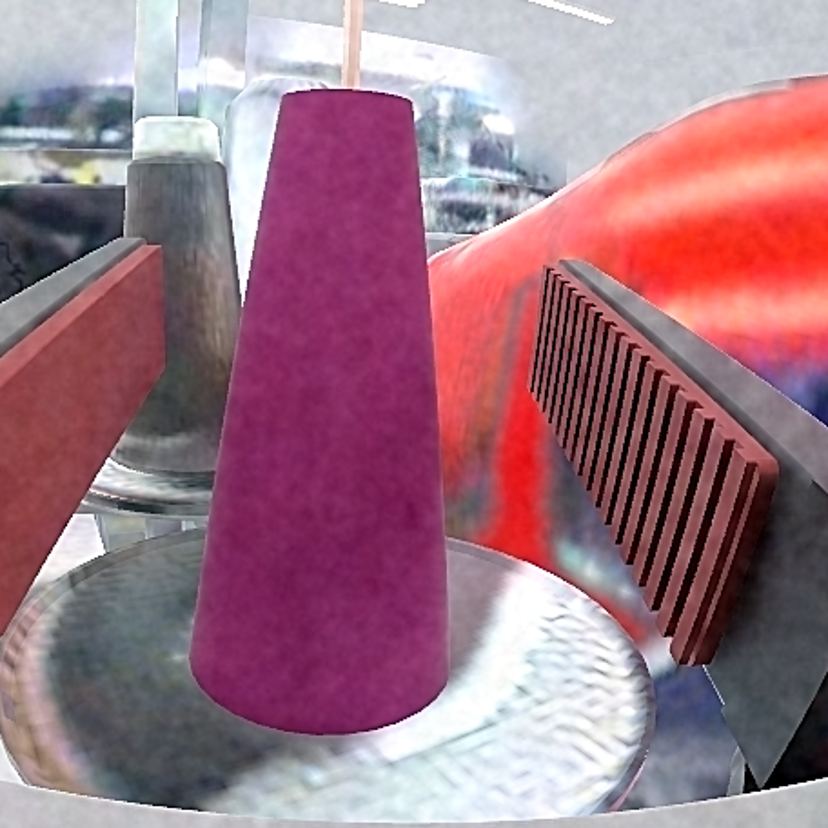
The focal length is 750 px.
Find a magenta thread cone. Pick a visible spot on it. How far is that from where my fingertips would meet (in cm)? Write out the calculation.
Where the fingertips would meet: pixel (349, 309), depth ≈ 12.3 cm
Magenta thread cone: pixel (333, 413), depth ≈ 10.9 cm
Forward = object depth − fingertip depth = 10.9 − 12.3 = -1.4 cm
Right of the fingertips ≈ -0.3 cm
Down from the fingertips ≈ 1.6 cm
Straight-line distance = √(forward² + right² + down²) = √((-1.4)² + (-0.3)² + 1.6²) = 2.1 cm
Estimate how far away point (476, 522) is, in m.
0.291
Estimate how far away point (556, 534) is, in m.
0.249
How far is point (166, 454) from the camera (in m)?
0.226
